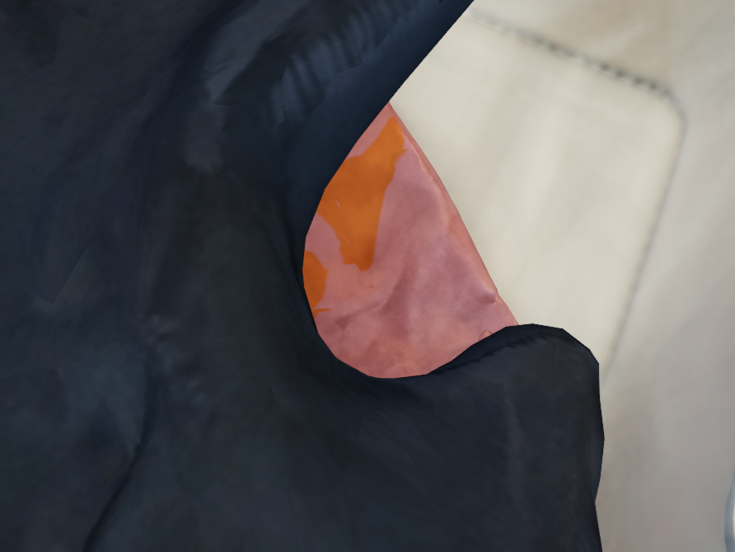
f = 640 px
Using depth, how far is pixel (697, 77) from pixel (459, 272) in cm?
13.5
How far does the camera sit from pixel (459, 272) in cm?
22.6
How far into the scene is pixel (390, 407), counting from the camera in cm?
12.0
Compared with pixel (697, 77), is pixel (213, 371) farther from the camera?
No.
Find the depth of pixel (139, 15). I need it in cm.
16.0
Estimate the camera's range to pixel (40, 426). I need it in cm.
10.1
